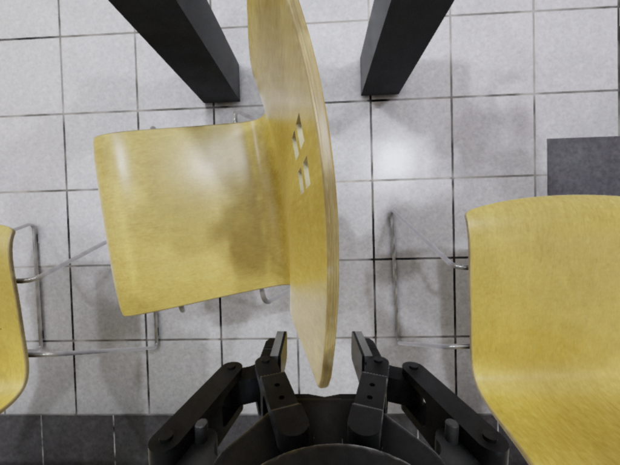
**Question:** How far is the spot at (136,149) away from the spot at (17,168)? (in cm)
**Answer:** About 92.9 cm apart.

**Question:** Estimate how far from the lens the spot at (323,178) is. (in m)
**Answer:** 0.183 m from the camera.

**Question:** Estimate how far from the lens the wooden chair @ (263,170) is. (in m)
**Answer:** The camera is 0.596 m from the wooden chair @ (263,170).

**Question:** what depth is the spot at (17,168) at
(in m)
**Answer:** Estimated at 1.068 m.

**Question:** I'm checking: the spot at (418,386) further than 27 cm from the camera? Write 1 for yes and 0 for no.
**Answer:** 0

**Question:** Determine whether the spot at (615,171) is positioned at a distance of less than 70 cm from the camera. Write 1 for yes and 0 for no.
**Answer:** 0

